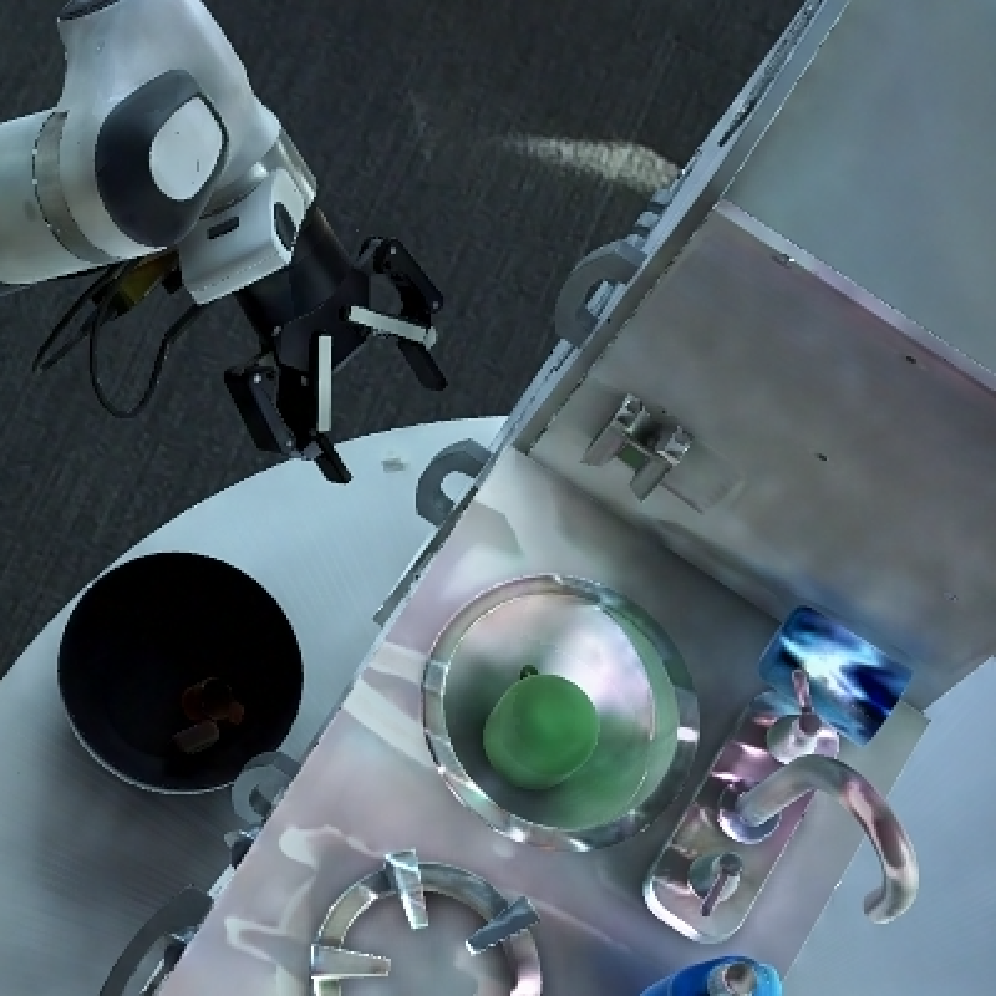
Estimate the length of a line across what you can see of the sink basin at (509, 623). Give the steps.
Real size ≈ 16.8 cm
Opposite edges: (458, 611), (662, 815)
Apparent size = √((662 - 458)² + (815 - 611)²) = 288 px
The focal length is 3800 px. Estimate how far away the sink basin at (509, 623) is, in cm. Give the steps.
Depth = focal length × real size / apparent size = 3800 × 16.8 / 288 = 221.7 cm
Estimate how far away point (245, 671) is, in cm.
267.1
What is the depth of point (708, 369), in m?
2.068
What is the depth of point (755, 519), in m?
2.182
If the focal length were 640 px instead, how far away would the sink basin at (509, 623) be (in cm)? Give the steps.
Depth = focal length × real size / apparent size = 640 × 16.8 / 288 = 37.3 cm
